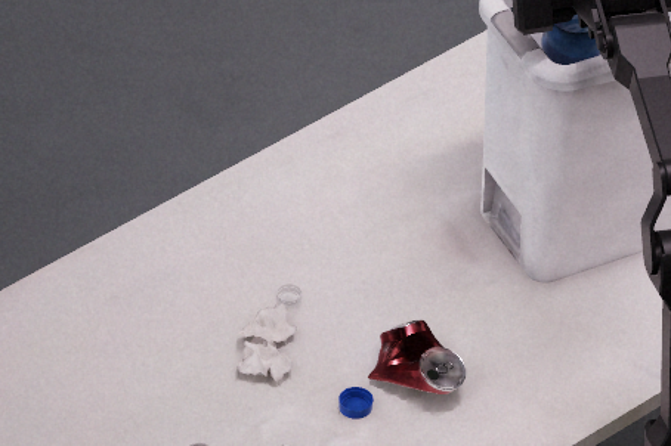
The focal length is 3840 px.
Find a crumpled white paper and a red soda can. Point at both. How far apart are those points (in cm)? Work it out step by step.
Crumpled white paper: pixel (268, 334), depth ≈ 444.0 cm
Red soda can: pixel (396, 364), depth ≈ 441.1 cm
Offset in the image plane ≈ 15.3 cm
Depth offset = 444.0 - 441.1 = 2.9 cm
Straight-line distance = √(offset in the image plane² + depth offset²) = √(15.3² + 2.9²) = 15.6 cm
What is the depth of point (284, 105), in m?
5.923
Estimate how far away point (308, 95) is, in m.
5.946
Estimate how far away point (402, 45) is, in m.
6.055
